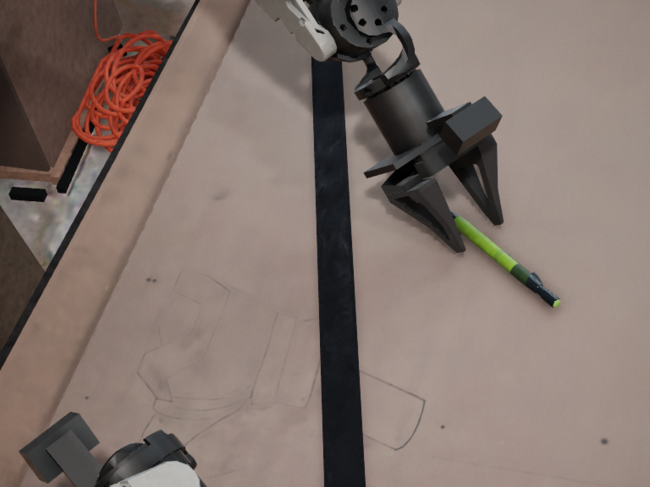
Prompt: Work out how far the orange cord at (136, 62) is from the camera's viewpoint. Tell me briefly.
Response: I'd estimate 2508 mm.

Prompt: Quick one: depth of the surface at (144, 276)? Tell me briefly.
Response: The camera is 1102 mm from the surface at (144, 276).

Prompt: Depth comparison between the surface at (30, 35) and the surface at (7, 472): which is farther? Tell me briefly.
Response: That would be the surface at (30, 35).

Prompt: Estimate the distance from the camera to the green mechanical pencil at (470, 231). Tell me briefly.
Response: Roughly 1085 mm.

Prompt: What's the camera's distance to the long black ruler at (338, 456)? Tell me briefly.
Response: Depth: 954 mm.

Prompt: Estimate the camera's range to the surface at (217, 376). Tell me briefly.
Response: That's 1020 mm.

